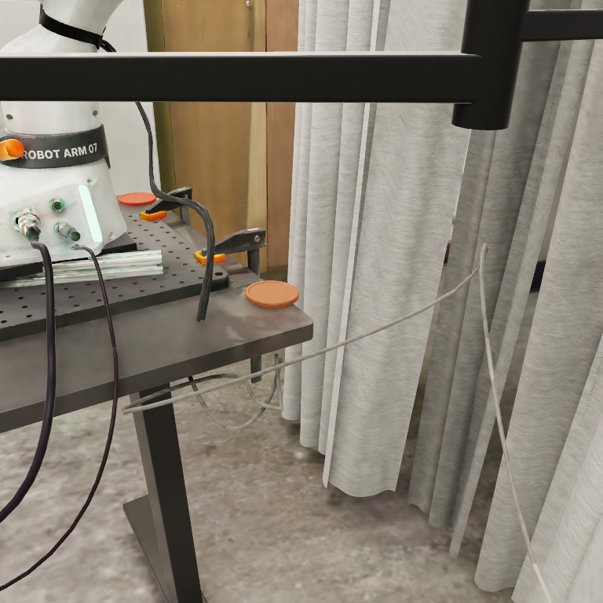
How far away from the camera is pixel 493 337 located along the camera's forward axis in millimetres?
1169

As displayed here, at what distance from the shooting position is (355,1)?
1.118m

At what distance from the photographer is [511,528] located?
3.853 feet

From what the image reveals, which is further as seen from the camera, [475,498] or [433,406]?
[475,498]

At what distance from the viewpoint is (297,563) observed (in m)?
1.366

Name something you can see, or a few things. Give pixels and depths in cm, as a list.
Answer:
- orange lid (128, 200): 105.4 cm

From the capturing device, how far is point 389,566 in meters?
1.361

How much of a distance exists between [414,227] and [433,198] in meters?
0.070

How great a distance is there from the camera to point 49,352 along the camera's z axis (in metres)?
0.549

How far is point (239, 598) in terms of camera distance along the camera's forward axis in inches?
50.59

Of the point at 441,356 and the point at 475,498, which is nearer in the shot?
the point at 441,356

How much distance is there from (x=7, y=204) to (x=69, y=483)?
113.3cm

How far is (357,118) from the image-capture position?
121.0 centimetres

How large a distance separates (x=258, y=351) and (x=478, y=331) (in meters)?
0.655

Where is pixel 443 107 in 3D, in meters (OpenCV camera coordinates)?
(0.263, -0.359, 1.079)

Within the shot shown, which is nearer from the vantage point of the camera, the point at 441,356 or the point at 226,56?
the point at 226,56

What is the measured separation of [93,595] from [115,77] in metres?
1.324

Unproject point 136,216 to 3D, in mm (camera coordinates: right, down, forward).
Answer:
(-269, -139, 945)
